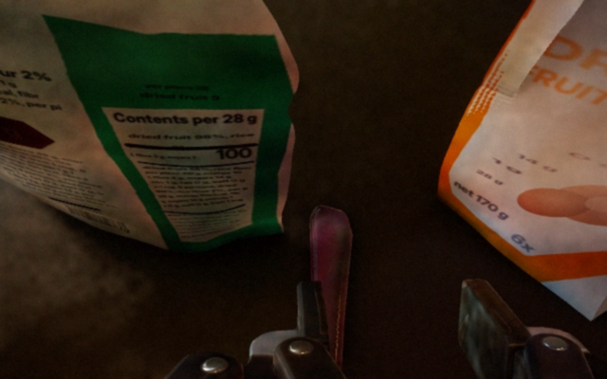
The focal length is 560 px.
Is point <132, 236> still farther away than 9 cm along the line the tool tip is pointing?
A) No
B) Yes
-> B) Yes
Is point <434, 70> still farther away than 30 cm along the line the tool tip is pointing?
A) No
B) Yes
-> A) No
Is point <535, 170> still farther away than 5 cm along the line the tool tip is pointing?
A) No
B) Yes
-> B) Yes
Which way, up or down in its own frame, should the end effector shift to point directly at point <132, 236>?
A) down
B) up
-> A) down
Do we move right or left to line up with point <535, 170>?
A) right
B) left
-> A) right
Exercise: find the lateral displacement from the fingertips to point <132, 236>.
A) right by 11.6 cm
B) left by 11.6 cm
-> B) left by 11.6 cm
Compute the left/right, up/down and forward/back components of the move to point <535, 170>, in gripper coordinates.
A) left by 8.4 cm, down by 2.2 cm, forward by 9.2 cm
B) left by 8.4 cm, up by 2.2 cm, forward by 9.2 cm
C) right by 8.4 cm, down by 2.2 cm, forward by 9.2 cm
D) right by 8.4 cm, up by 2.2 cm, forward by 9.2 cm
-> D) right by 8.4 cm, up by 2.2 cm, forward by 9.2 cm
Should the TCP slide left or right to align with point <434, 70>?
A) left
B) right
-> B) right
